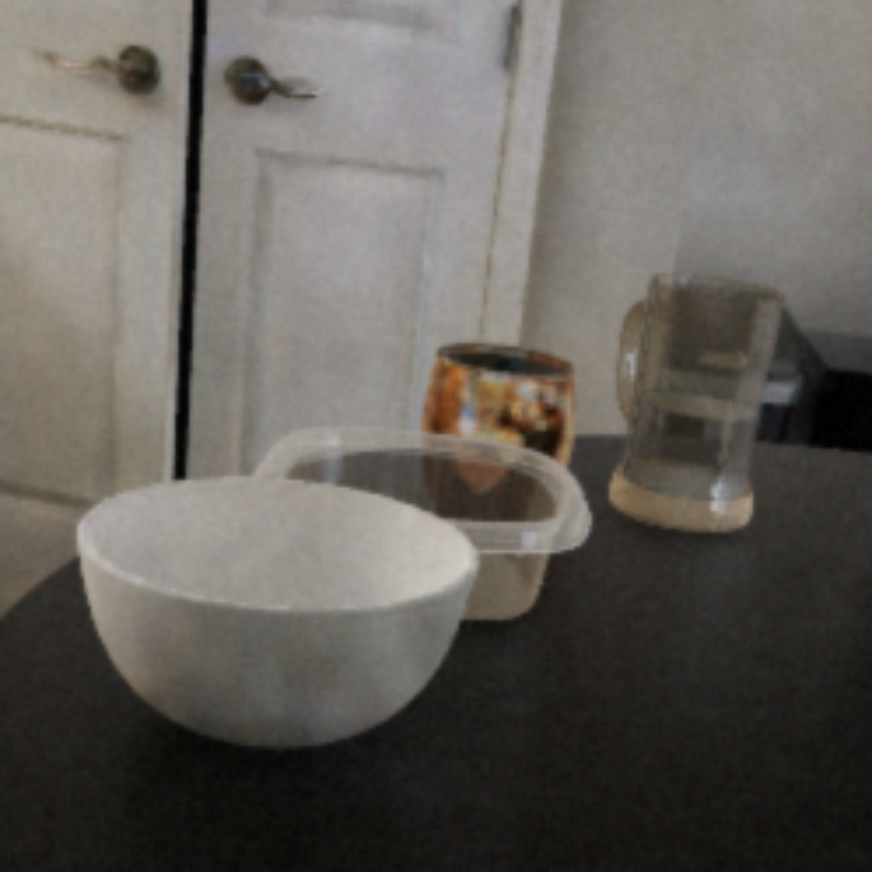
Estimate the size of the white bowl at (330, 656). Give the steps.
True size ≈ 14.3 cm
Opposite edges: (87, 601), (458, 625)
Size in pixels = sqrt((458 - 87)^2 + (625 - 601)^2) = 372 px
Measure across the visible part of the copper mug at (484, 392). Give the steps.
True size ≈ 9.0 cm
Opposite edges: (427, 378), (573, 414)
Size in pixels = sqrt((573 - 427)^2 + (414 - 378)^2) = 150 px
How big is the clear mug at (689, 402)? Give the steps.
True size ≈ 17.4 cm
Opposite edges: (670, 528), (709, 277)
Size in pixels = sqrt((709 - 670)^2 + (528 - 277)^2) = 254 px
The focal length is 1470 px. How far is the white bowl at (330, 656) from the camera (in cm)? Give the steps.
Distance from the camera = focal length * true size / size in pixels = 1470 * 14.3 / 372 = 56.5 cm
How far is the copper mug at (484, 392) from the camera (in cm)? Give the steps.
Distance from the camera = focal length * true size / size in pixels = 1470 * 9.0 / 150 = 88.2 cm
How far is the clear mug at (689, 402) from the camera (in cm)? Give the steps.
Distance from the camera = focal length * true size / size in pixels = 1470 * 17.4 / 254 = 100.7 cm
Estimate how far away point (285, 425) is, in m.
2.329
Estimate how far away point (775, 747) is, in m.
0.663
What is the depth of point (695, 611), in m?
0.815
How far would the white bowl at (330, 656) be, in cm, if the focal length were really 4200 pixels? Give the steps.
Distance from the camera = focal length * true size / size in pixels = 4200 * 14.3 / 372 = 161.5 cm
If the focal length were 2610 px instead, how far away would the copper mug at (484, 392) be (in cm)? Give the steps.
Distance from the camera = focal length * true size / size in pixels = 2610 * 9.0 / 150 = 156.6 cm
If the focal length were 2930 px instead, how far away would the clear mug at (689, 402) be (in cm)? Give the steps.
Distance from the camera = focal length * true size / size in pixels = 2930 * 17.4 / 254 = 200.7 cm
